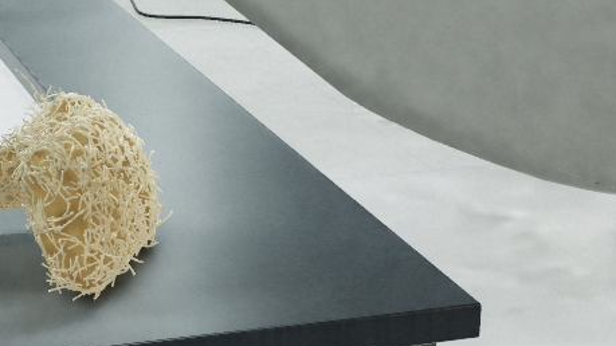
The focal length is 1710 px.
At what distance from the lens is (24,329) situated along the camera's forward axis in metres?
0.497

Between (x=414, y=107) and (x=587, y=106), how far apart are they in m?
0.034

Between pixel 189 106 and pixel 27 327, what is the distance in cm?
24.6

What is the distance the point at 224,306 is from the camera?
51.8 centimetres

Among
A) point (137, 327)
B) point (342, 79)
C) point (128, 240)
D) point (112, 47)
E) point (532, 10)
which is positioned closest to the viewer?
point (532, 10)

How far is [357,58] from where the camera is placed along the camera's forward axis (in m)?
0.317

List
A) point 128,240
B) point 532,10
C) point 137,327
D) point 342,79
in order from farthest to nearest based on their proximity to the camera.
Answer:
point 128,240 → point 137,327 → point 342,79 → point 532,10

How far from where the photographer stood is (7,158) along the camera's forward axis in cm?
52.8

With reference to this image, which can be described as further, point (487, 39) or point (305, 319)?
point (305, 319)

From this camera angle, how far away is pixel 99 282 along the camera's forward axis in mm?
519

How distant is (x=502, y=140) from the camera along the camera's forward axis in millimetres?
308

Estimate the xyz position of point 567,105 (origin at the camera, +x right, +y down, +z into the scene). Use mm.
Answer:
(45, -12, 298)

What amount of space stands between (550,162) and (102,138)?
261mm

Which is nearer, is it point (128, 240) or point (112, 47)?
point (128, 240)

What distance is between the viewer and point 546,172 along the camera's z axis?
1.011 feet

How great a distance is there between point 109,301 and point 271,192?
11.9cm

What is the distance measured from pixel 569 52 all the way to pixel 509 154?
0.025 m

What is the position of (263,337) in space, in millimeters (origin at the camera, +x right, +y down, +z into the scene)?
(-13, 48, 503)

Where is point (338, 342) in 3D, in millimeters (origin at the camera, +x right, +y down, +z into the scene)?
(9, 51, 513)

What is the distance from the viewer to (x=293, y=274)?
0.546 meters

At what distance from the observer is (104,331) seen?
0.497m

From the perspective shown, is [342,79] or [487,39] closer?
[487,39]
